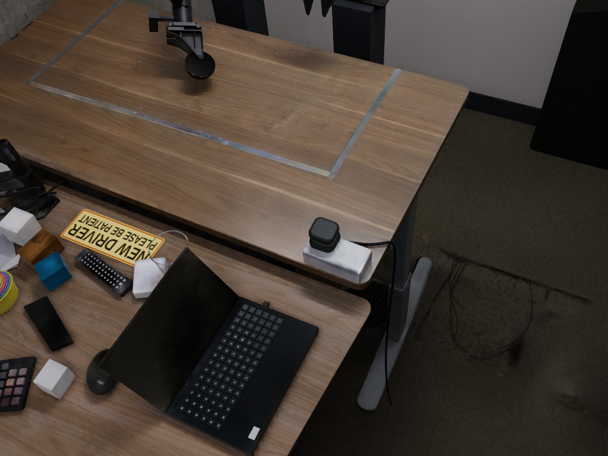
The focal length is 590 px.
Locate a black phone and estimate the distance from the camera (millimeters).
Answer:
(50, 332), 1356 millimeters

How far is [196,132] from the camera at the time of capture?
1663 mm

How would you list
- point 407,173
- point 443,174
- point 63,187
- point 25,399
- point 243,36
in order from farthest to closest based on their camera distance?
point 443,174 > point 243,36 > point 63,187 > point 407,173 > point 25,399

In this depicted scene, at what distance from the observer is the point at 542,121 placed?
256.2cm

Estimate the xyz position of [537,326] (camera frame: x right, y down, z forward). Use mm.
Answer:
(857, 363, 2181)

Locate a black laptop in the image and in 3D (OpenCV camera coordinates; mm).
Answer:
(200,325), at (-223, 210, 1289)

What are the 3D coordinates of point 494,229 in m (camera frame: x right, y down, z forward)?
(0.787, 0.006, 2.458)

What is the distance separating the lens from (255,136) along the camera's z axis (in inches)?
64.31

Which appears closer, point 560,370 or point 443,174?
point 560,370

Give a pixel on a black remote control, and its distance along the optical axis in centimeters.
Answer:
(120, 287), 141.1 centimeters

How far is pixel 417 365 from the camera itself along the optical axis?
2126mm

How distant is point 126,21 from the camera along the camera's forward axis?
2.021 m

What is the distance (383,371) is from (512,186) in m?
1.058

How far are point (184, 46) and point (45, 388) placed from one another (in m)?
1.034

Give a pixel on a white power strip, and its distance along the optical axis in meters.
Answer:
(351, 254), 1.317 meters

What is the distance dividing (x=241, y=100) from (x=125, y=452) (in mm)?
999

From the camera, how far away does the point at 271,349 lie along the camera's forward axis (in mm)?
1280

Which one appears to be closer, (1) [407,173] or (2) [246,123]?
(1) [407,173]

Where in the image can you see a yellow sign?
(108,230)

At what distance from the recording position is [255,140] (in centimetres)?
162.5

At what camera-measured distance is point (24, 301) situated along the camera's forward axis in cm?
142.7

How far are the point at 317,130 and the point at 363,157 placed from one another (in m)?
0.163
